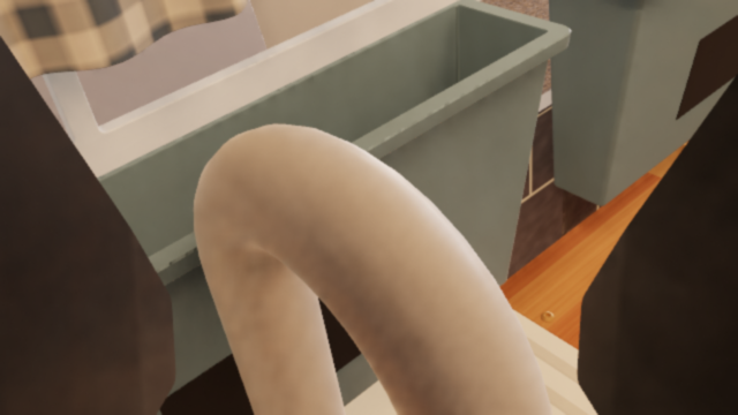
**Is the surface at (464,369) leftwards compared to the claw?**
No

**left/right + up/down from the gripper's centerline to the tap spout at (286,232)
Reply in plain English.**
Move 16 mm to the left and 4 mm up.

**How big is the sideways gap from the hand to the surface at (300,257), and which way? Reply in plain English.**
That's 13 mm to the left.

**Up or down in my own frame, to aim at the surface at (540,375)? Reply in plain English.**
Go down to aim at the surface at (540,375).

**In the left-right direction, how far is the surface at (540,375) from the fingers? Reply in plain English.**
29 mm to the right, roughly.

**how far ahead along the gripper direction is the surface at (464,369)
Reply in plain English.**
Something like 21 mm.

